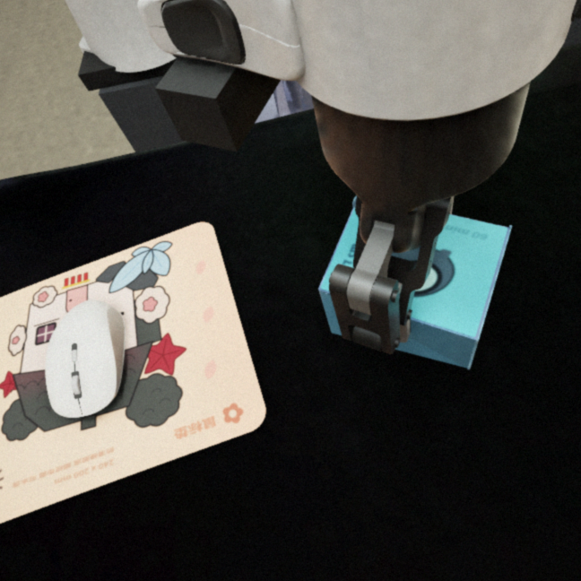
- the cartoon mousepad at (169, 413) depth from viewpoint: 40 cm
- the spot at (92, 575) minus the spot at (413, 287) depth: 12 cm
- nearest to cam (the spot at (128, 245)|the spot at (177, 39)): the spot at (177, 39)
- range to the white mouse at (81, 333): 41 cm
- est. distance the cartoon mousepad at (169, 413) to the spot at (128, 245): 18 cm
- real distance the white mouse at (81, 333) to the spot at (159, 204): 16 cm
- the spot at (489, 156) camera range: 17 cm
